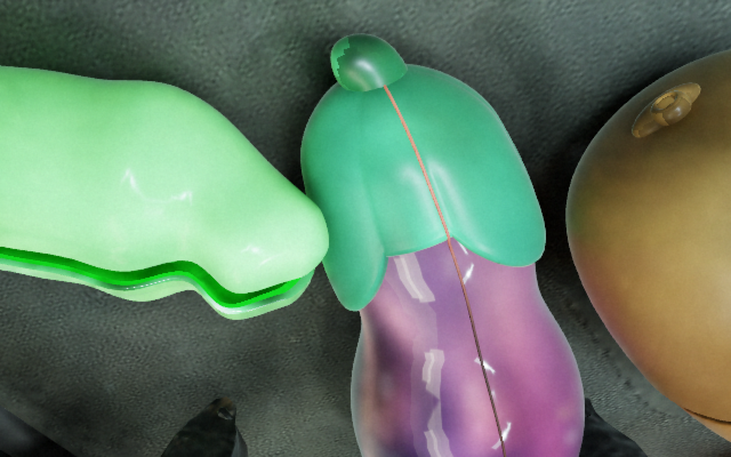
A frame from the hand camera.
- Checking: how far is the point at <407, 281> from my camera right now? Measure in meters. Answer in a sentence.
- The estimated depth of the point at <407, 281> from the camera is 0.077 m.
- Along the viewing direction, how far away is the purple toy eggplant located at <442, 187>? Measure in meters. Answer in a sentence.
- The camera is separated from the purple toy eggplant located at <442, 187> by 0.072 m.
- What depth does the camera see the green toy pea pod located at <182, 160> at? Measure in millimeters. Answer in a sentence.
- From where the picture was taken, the green toy pea pod located at <182, 160> is about 72 mm away.
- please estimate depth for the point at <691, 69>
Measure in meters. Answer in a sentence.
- Relative to the camera, the point at <691, 69> sits at a depth of 0.077 m.
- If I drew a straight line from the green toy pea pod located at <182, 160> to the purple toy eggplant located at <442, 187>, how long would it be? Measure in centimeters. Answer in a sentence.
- The segment joining the green toy pea pod located at <182, 160> and the purple toy eggplant located at <442, 187> has a length of 3.0 cm.
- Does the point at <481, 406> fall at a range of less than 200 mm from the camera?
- yes
